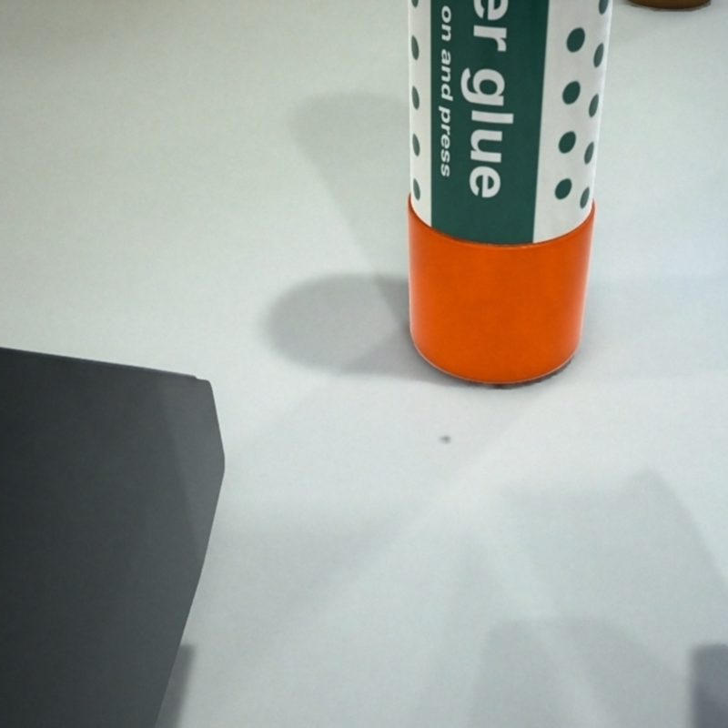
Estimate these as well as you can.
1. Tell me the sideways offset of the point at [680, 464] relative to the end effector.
It comes to 2.6 cm to the right.
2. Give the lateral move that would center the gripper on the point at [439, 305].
Around 0.9 cm to the left.
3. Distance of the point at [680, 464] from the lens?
15.3 cm from the camera.
